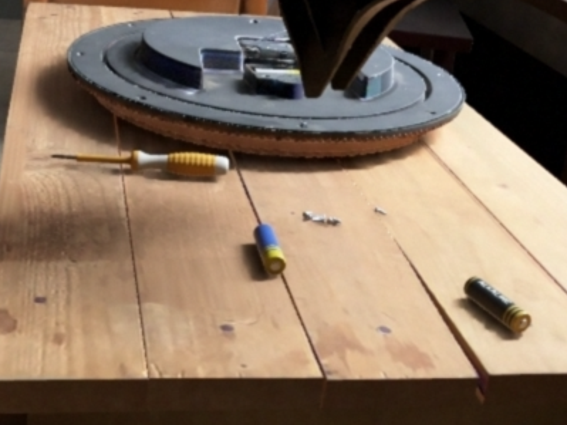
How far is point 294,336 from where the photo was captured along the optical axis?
569 mm

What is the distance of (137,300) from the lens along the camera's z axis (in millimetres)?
585

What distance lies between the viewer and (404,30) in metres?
1.697

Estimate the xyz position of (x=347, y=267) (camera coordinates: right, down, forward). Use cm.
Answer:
(4.2, 3.7, 65.7)

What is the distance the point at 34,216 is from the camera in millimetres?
673

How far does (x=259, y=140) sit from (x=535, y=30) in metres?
1.279

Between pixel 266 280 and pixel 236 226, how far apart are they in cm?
8.0

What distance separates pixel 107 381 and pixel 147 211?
0.215 meters

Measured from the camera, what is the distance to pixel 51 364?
20.20 inches

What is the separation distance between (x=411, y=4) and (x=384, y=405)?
0.280 m

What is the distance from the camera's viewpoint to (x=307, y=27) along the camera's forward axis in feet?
2.225

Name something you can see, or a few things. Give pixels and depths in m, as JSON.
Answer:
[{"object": "yellow screwdriver", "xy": [201, 169], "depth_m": 0.763}]

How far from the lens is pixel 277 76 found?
2.892 feet

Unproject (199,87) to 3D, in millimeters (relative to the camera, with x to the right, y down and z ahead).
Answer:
(-75, -112, 866)

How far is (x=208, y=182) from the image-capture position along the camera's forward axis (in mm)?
766
